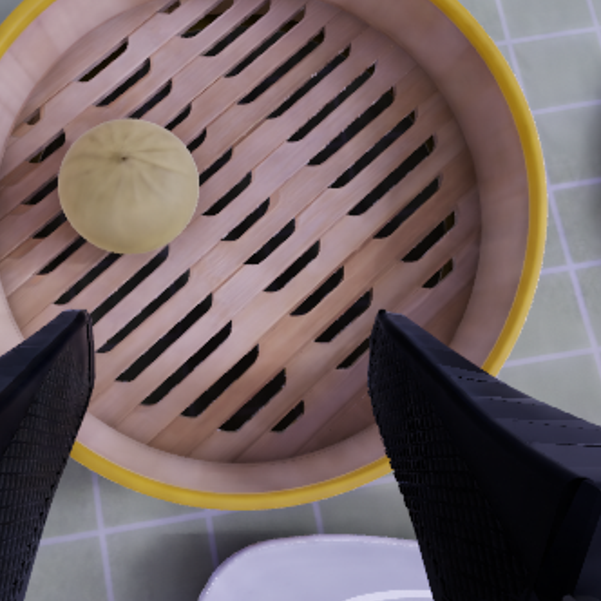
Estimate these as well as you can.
**If you measured straight from the surface at [496, 85] to the yellow steamed bun @ [105, 203] with a ruler, what would you get? Use a full sentence.**
As the crow flies, the surface at [496, 85] to the yellow steamed bun @ [105, 203] is 153 millimetres.

**What depth would a depth sensor at the camera report for the surface at [502, 212]? Use a full sentence.**
The range from the camera to the surface at [502, 212] is 206 millimetres.

**how far away is the yellow steamed bun @ [105, 203] from the camera in this shot
Use a full sentence.**
The yellow steamed bun @ [105, 203] has a depth from the camera of 160 millimetres.

**As seen in the photo, which lies farther from the camera: the surface at [129, 189] or the surface at [496, 85]? Use a full sentence.**
Looking at the surface at [129, 189] and the surface at [496, 85], the one further back is the surface at [496, 85].

**So how far away from us is the surface at [133, 339] in this picture? Use a full sentence.**
Along the camera's viewing axis, the surface at [133, 339] is 197 millimetres out.

**Camera-to-surface at [321, 393] range? Use a full sentence.**
The surface at [321, 393] appears at a camera distance of 210 millimetres.

